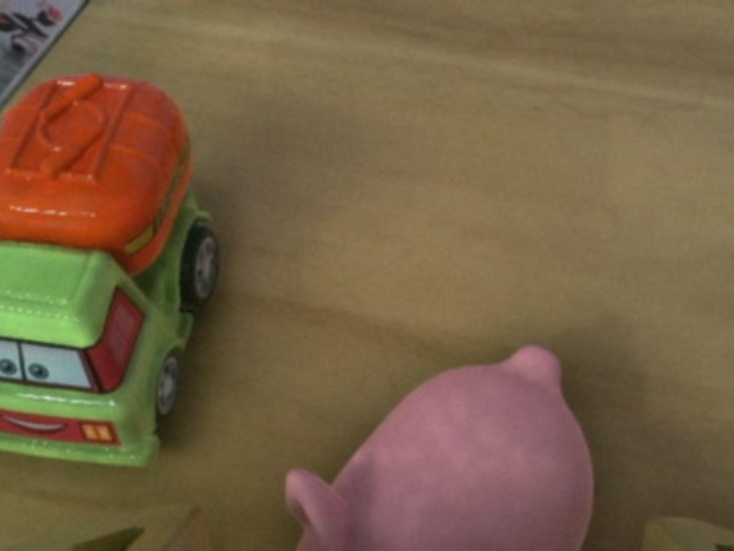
Q: Tell me by how much the surface at (210, 319) is farther from the camera than the surface at (34, 221). No need to be exact.
A: 0.03 m
Q: closer one? the toy truck at (32, 309) / the surface at (506, 352)
A) the toy truck at (32, 309)
B) the surface at (506, 352)
A: A)
Q: Estimate how far from the lens the surface at (606, 537) is.
A) 0.03 m
B) 0.06 m
C) 0.11 m
A: C)
Q: Is the surface at (682, 476) in excess of 0.2 m from the lens?
A) No
B) Yes
A: A)
